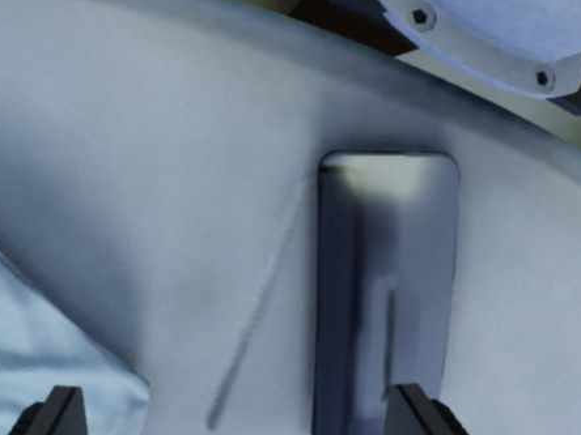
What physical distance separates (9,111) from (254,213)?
13.7 centimetres

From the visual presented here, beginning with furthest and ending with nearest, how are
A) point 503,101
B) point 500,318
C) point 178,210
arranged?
point 503,101
point 500,318
point 178,210

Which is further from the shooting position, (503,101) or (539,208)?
(503,101)

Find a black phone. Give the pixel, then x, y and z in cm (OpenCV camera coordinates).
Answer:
[398, 251], at (5.5, 1.7, 26.0)

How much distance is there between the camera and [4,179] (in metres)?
0.24

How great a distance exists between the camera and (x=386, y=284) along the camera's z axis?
0.860ft

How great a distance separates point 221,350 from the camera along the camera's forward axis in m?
0.27

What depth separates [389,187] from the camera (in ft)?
0.83

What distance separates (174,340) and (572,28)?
255 mm

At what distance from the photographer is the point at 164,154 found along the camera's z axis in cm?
24.8

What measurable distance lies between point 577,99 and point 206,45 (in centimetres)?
21.2

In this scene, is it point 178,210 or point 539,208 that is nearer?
point 178,210

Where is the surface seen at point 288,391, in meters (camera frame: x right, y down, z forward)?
(0.000, 0.099, 0.283)

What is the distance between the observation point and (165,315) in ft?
0.86

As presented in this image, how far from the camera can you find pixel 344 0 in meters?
0.24

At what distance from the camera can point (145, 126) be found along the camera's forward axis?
24.4cm

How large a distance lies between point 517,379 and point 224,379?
0.633 feet

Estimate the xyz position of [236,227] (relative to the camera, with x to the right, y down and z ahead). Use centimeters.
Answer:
(-2.8, 0.5, 26.1)
